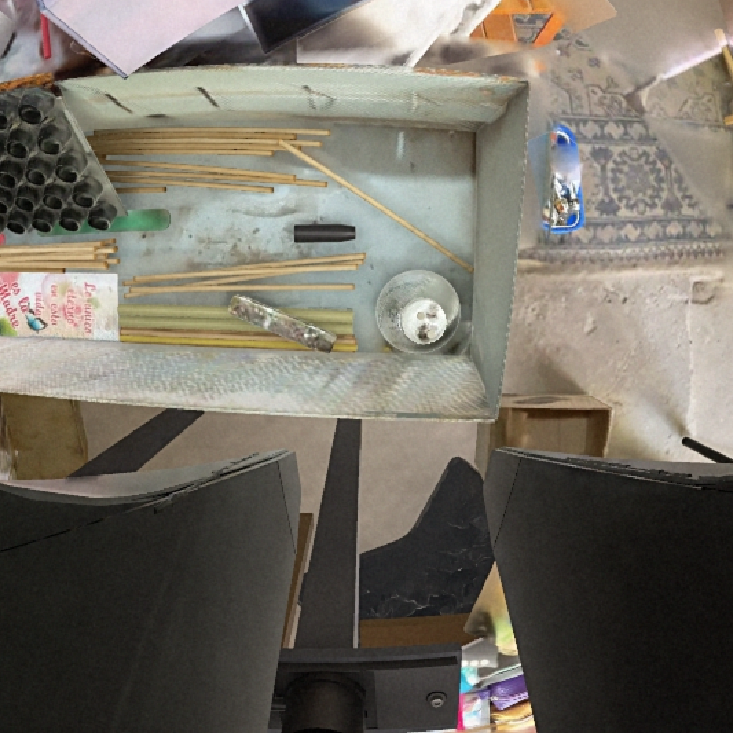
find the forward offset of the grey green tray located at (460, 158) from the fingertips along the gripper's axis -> 0.229 m more.
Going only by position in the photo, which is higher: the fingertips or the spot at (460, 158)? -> In the photo, the spot at (460, 158) appears higher than the fingertips.
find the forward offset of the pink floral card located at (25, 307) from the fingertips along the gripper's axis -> 0.198 m more.
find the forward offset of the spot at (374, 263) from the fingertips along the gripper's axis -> 0.206 m more.
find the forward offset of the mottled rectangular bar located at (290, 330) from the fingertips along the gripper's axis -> 0.177 m more.
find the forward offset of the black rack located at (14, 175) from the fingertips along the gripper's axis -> 0.182 m more.
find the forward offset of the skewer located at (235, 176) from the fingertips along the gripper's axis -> 0.223 m more.
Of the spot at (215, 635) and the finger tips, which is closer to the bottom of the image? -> The spot at (215, 635) is nearer the bottom of the image than the finger tips.
